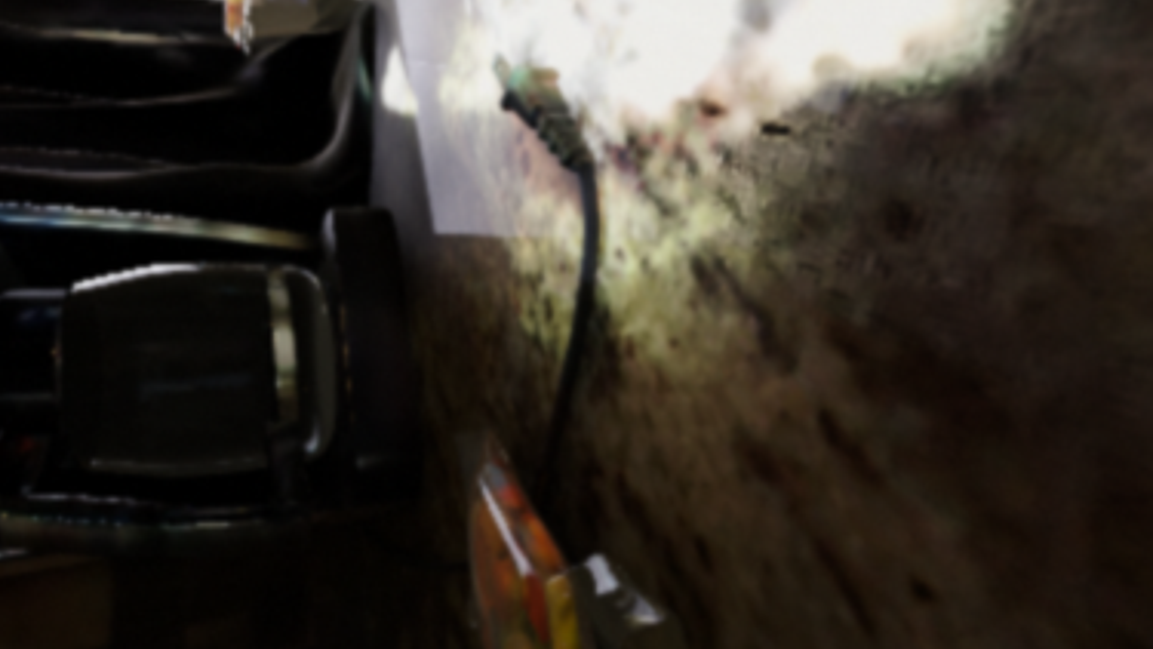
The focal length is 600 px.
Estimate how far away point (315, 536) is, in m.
0.532
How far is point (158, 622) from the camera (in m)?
0.466
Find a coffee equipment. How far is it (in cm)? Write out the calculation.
Position in the image: (241, 398)
Edge pixels: (153, 268), (153, 556)
Apparent size = 556 - 268 = 288 px
Real size ≈ 15.9 cm
Distance from the camera = focal length · real size / apparent size = 600 · 15.9 / 288 = 33.1 cm
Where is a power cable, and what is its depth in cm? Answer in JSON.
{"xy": [545, 112], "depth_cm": 18.3}
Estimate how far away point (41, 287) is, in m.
0.410
